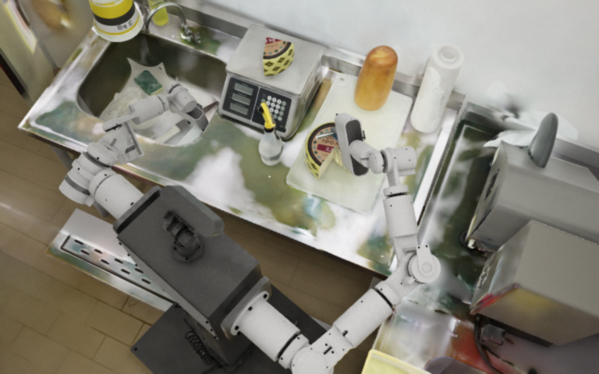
the white upright roll at (426, 115) distance from the grey machine at (527, 275) (metres): 0.79
viewer distance to the grey machine at (527, 275) (metres): 1.40
the orange brown cylinder at (373, 85) distance from the white crumpled sheet at (520, 136) (metres): 0.54
Euclidean distance the surface at (246, 344) to the weighing scale platter at (248, 69) (metres): 1.04
depth of the white crumpled sheet at (520, 136) (metres): 2.02
the weighing scale platter at (248, 69) z distance from camera (metres): 2.05
the surface at (306, 347) vs the white upright roll at (426, 115) nearer: surface at (306, 347)
the orange brown cylinder at (373, 85) camera depth (metres): 2.01
